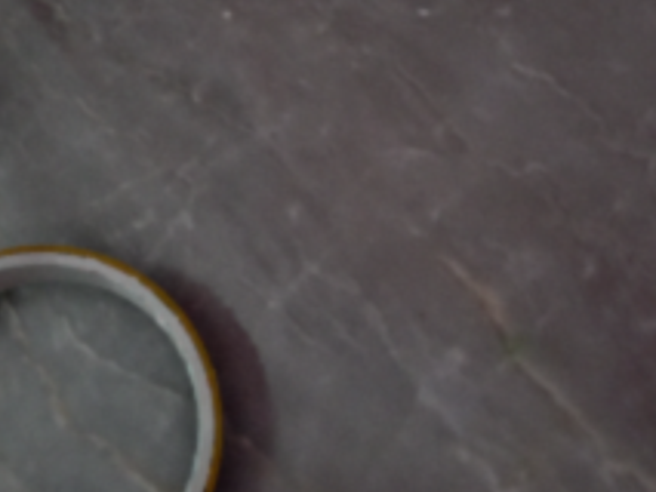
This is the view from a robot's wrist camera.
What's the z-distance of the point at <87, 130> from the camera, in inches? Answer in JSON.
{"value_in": 5.7}
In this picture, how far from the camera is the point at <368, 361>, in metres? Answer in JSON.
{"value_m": 0.146}
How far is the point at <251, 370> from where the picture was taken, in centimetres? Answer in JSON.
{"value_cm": 13.7}
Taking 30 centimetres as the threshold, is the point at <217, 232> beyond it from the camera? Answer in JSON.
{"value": false}
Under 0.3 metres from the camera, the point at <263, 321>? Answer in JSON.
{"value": true}
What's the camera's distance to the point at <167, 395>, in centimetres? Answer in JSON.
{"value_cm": 12.8}
